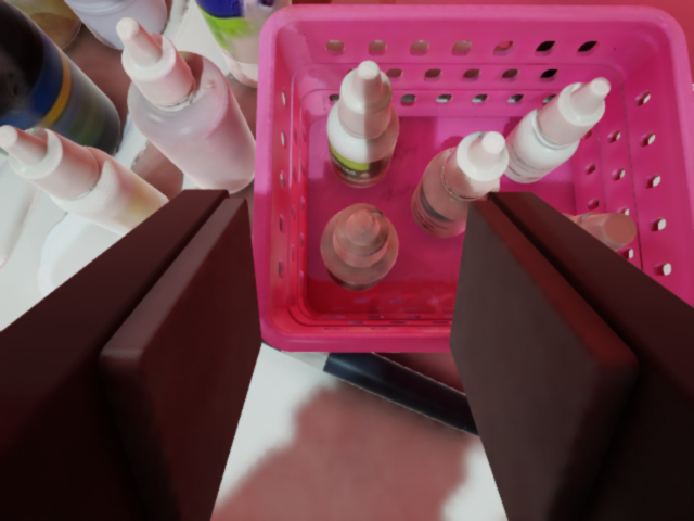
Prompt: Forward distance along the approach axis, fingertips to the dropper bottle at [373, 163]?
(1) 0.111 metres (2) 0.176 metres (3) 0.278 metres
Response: (1)

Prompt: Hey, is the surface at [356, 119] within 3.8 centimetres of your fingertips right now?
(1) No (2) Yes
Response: (1)

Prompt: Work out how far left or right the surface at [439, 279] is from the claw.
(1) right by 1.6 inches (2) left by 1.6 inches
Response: (1)

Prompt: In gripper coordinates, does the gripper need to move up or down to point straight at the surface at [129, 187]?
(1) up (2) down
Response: (2)

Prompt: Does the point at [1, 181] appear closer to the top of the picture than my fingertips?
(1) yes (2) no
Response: (1)

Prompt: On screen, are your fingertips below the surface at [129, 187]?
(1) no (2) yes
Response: (2)

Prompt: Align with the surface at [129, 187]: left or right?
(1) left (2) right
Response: (1)

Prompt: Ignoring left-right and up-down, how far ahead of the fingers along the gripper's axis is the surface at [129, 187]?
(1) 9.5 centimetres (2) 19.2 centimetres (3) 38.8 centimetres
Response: (1)

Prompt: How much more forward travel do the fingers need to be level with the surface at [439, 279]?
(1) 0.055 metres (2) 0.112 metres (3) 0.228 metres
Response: (2)

